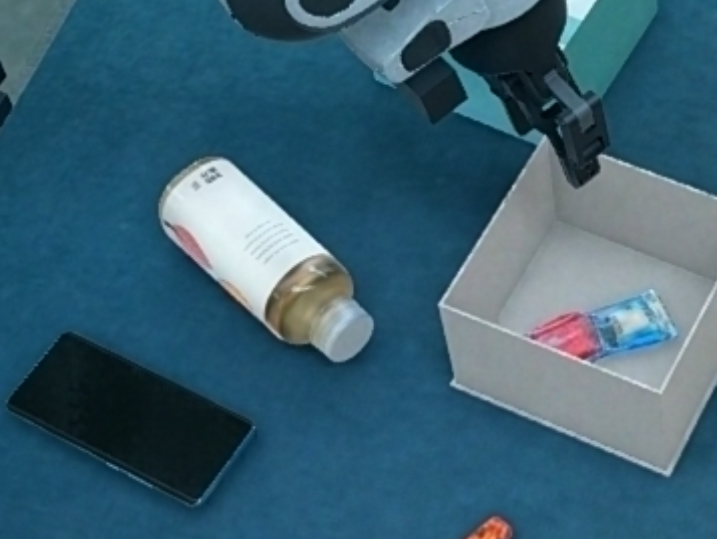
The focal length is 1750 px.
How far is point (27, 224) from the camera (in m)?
1.286
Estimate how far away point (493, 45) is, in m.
0.979
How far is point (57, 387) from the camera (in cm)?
120.4
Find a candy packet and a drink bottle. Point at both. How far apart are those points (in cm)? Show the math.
Candy packet: pixel (653, 324), depth: about 121.0 cm
Drink bottle: pixel (260, 260), depth: about 118.7 cm
Gap across the image: about 27.2 cm
Depth gap = 121.0 - 118.7 = 2.3 cm
Straight-line distance = sqrt(gap across the image^2 + depth gap^2) = sqrt(27.2^2 + 2.3^2) = 27.3 cm
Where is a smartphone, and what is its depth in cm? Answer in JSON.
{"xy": [207, 435], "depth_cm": 117.9}
